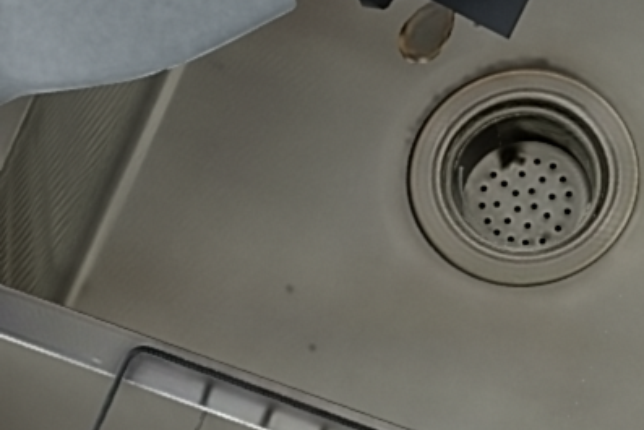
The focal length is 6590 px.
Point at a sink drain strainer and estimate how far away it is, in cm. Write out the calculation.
Pixel: (482, 151)
Edge pixels: (457, 214), (591, 147)
Apparent span = √((591 − 457)² + (214 − 147)²) = 150 px
Physical span ≈ 7.2 cm
Distance from the camera = focal length × physical span / apparent span = 6590 × 7.2 / 150 = 316.3 cm
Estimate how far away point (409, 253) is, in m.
3.13
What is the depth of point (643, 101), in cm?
315.7
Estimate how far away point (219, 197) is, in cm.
313.8
